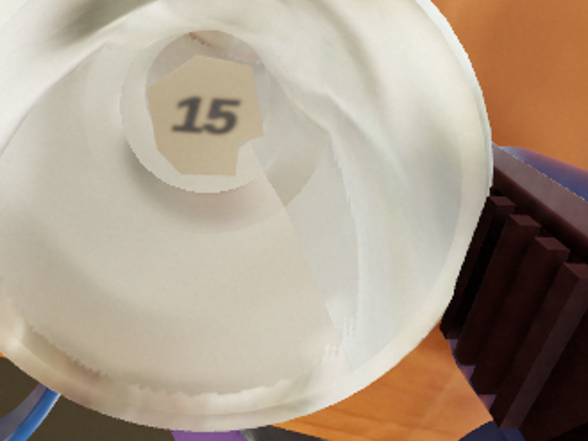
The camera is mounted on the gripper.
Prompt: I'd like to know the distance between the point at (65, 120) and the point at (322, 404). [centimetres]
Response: Roughly 7 centimetres.

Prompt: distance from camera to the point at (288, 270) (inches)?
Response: Roughly 4 inches.

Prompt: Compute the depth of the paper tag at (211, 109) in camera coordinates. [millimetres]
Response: Roughly 108 millimetres.

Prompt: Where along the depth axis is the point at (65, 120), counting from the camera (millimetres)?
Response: Roughly 82 millimetres.

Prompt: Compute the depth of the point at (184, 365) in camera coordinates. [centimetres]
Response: Roughly 7 centimetres.

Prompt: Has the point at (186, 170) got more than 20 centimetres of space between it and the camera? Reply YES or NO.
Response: NO.

